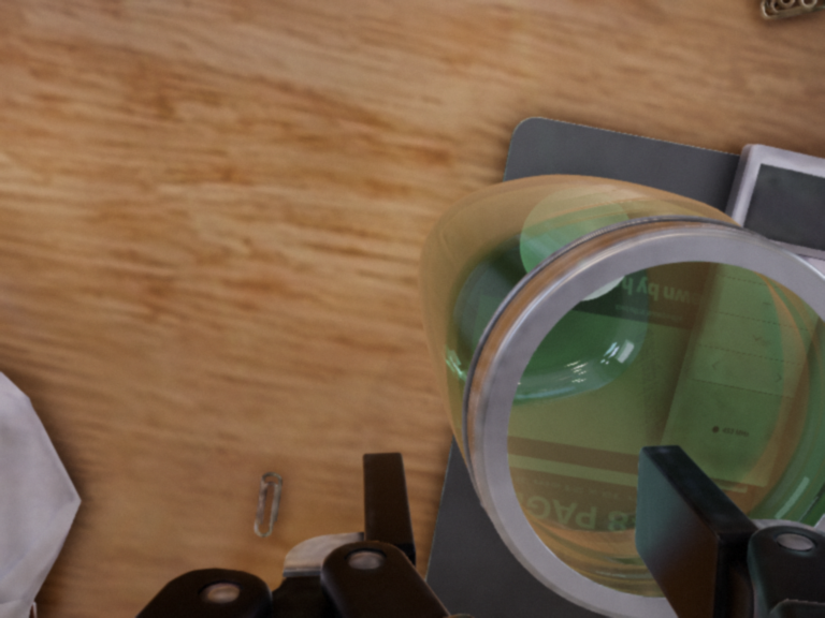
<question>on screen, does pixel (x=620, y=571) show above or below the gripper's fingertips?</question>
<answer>below</answer>
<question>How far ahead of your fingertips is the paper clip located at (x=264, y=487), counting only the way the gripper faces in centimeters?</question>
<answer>~18.7 cm</answer>
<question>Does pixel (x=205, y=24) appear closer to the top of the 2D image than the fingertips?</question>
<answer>yes</answer>
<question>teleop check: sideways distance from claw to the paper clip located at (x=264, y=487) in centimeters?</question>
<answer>left by 6.8 cm</answer>
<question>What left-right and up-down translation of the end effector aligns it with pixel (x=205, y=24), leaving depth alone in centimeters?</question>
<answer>left by 8.3 cm, up by 9.7 cm</answer>
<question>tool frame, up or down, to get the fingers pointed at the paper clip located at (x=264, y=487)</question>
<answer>down</answer>
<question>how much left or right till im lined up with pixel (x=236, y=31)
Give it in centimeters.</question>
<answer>left by 7.2 cm</answer>
